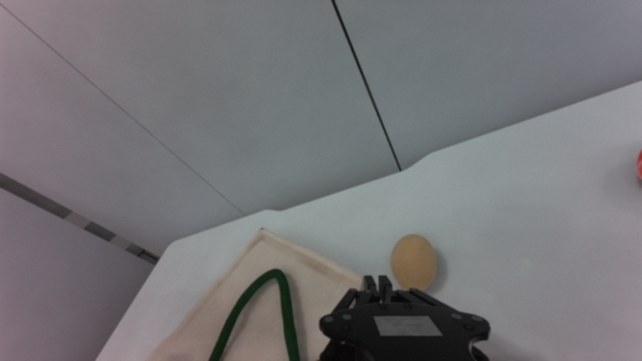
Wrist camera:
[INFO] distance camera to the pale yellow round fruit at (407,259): 24.9 cm
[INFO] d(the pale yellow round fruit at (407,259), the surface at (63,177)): 78.0 cm
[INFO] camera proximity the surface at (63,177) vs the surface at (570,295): The surface at (570,295)
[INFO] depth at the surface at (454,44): 30.8 cm
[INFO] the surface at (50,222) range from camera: 59.4 cm
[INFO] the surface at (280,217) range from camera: 51.1 cm
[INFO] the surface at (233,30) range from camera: 31.1 cm
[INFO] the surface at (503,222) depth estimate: 28.0 cm
